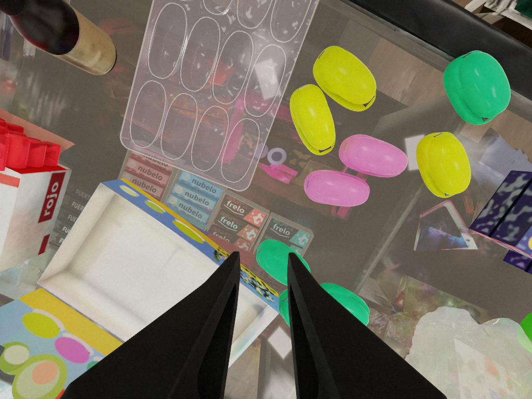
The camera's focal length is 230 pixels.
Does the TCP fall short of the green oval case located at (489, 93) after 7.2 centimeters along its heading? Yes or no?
yes
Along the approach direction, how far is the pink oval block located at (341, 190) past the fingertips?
8.7 centimeters
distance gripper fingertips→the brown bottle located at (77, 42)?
20.0 centimeters
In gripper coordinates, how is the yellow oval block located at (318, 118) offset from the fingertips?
right by 4.1 centimeters, then up by 5.3 centimeters, then forward by 10.4 centimeters
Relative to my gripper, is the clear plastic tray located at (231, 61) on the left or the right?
left
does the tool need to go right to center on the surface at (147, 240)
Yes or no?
no
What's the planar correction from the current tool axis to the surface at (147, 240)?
left by 12.3 centimeters, then down by 6.8 centimeters
